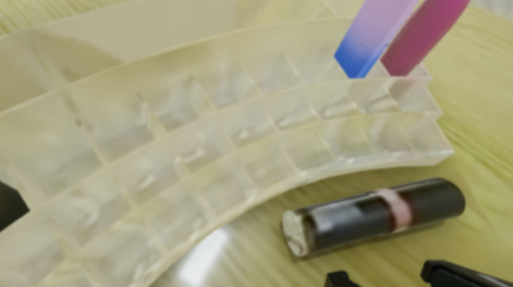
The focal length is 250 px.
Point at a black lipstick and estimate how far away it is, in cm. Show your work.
Pixel: (344, 229)
Edge pixels: (285, 235), (395, 208)
Apparent size = sqrt((395 - 285)^2 + (235 - 208)^2) = 113 px
Real size ≈ 4.7 cm
Distance = focal length * real size / apparent size = 250 * 4.7 / 113 = 10.4 cm
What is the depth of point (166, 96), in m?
0.134
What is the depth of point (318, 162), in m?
0.133
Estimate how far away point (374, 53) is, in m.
0.134
